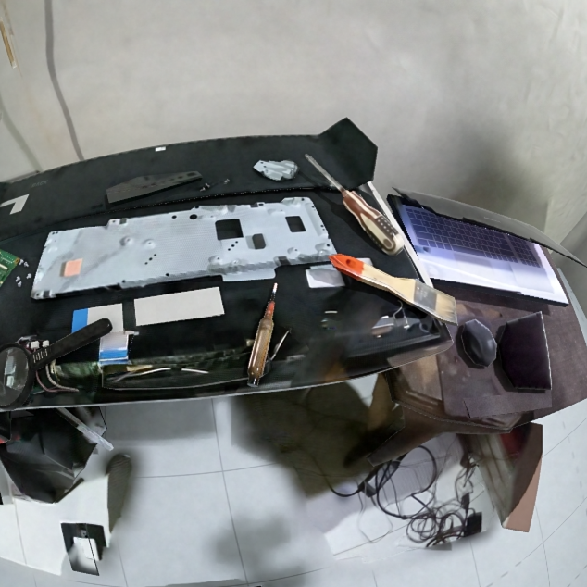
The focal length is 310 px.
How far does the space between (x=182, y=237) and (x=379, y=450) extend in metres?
0.615

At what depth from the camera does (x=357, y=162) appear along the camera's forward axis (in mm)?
467

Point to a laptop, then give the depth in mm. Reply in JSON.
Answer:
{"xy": [505, 243], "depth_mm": 640}

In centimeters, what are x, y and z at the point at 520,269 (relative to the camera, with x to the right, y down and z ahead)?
(54.1, -5.6, 59.0)

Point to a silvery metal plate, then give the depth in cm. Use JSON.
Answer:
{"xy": [194, 254], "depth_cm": 33.0}

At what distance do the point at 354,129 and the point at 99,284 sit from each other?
0.487 m

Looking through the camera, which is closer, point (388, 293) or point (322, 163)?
point (388, 293)

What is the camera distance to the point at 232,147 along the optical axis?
0.477 meters

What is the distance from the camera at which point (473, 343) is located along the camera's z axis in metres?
0.489

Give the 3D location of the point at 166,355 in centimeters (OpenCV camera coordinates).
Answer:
(-12.3, 6.0, 27.5)

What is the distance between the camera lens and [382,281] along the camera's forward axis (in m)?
0.335

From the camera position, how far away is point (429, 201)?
0.553 meters

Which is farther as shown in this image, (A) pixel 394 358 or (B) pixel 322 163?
(B) pixel 322 163

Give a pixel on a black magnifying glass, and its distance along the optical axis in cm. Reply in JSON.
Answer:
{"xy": [18, 377], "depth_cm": 21.7}

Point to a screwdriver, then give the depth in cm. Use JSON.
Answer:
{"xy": [380, 231], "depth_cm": 37.7}

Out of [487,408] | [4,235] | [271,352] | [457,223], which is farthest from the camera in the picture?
[457,223]

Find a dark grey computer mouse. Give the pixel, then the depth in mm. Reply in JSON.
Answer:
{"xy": [475, 349], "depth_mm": 483}

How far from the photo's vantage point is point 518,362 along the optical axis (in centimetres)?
47.2

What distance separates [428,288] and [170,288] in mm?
298

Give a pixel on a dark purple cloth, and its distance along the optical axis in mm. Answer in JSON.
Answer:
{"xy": [519, 346], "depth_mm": 492}

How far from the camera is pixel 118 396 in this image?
26.6 centimetres

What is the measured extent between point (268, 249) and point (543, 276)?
0.704 metres

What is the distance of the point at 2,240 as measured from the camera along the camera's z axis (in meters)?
0.315
